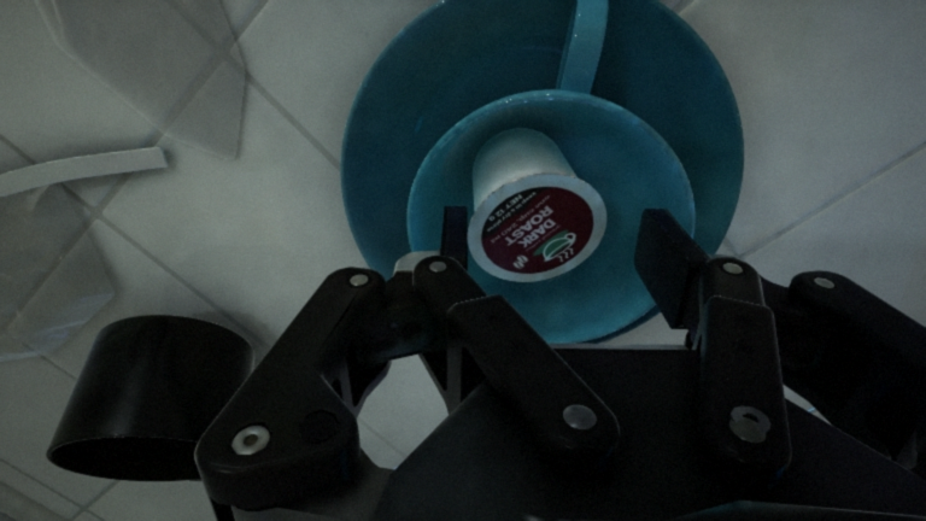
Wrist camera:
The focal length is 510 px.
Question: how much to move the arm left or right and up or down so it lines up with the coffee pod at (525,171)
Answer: 0.008 meters to the left and 0.016 meters up in the gripper frame.

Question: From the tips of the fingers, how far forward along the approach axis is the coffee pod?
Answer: Something like 0.012 meters.

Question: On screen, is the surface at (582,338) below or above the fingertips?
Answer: In the photo, the surface at (582,338) is below the fingertips.

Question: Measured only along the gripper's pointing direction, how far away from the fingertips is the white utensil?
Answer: 0.071 meters ahead.

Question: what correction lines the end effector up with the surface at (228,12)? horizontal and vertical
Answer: Go 0.124 meters to the left and 0.061 meters up.

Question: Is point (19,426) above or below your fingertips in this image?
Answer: In the image, point (19,426) is below the fingertips.

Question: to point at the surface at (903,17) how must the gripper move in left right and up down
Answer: Slide 0.138 meters to the right and 0.060 meters up.

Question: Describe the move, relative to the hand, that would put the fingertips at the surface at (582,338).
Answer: 0.019 meters to the right, 0.053 meters down and 0.008 meters forward, gripper frame.

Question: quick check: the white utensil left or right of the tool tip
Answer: It's left for the white utensil.

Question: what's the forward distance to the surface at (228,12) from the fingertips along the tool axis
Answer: Close to 0.077 meters.

